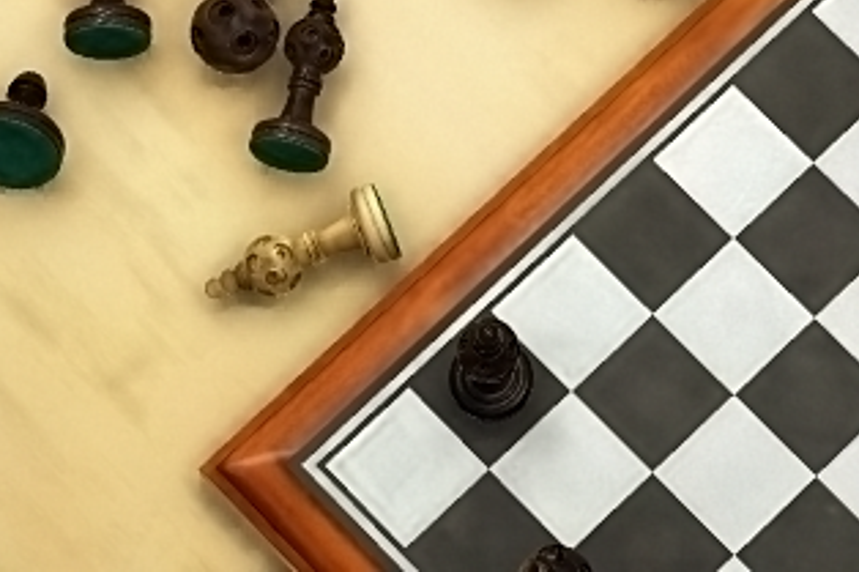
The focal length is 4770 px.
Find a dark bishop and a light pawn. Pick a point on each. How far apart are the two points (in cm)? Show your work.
Dark bishop: at (105, 23), depth ≈ 169.0 cm
Light pawn: at (362, 220), depth ≈ 166.6 cm
Difference in the image plane ≈ 11.4 cm
Depth difference = 169.0 - 166.6 = 2.4 cm
Total distance = √(difference in the image plane² + depth difference²) = √(11.4² + 2.4²) = 11.6 cm
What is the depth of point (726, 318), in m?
1.659
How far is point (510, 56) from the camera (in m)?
1.716
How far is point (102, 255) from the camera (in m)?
1.692
